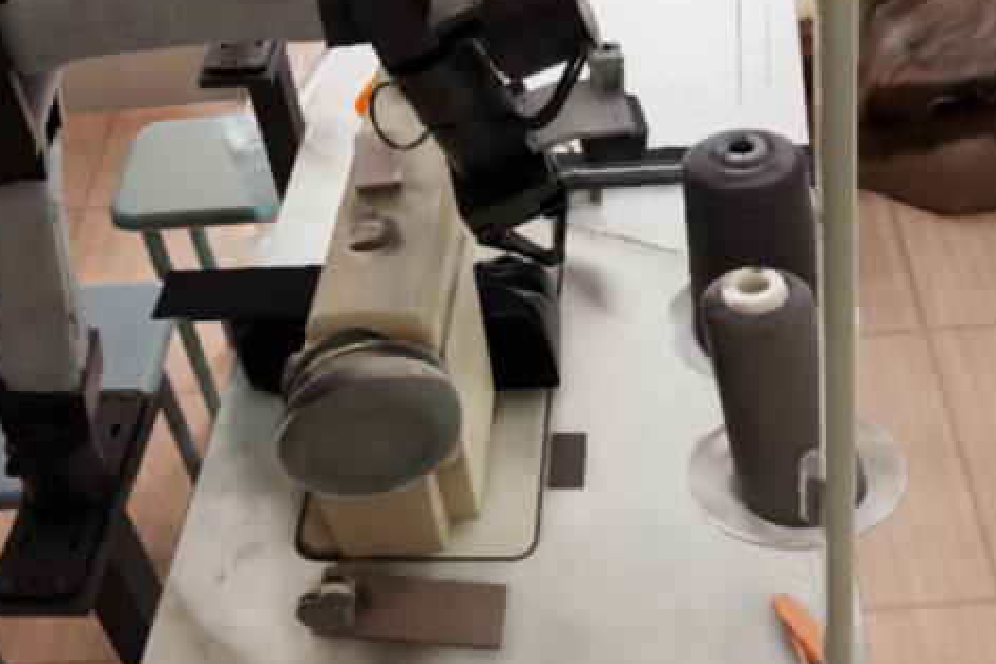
Operator: The sewing machine handwheel vs the thread stand, which is nearer the lens?
Robot: The thread stand
Operator: How broad is the sewing machine handwheel? (Unit: centimetres)
Robot: 11.3 centimetres
Operator: Distance between the orange thread snips @ (801, 637) and the sewing machine handwheel @ (368, 383) please
(Unit: centimetres)
Robot: 34.6 centimetres
